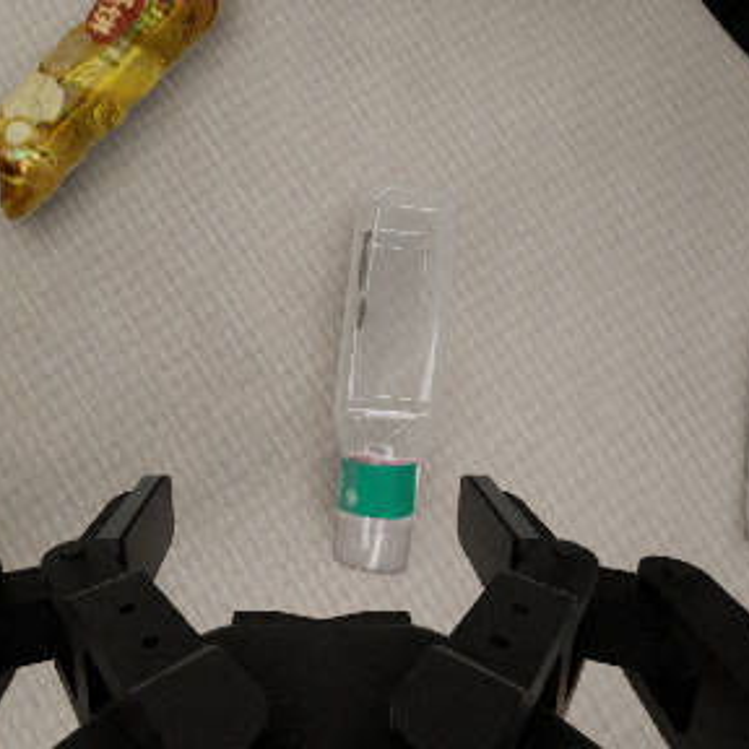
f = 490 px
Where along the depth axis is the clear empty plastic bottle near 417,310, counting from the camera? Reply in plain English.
Around 10.2 inches.
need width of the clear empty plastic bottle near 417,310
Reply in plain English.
I'd estimate 2.2 inches.
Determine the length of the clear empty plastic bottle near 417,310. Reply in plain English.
Best guess, 7.1 inches.
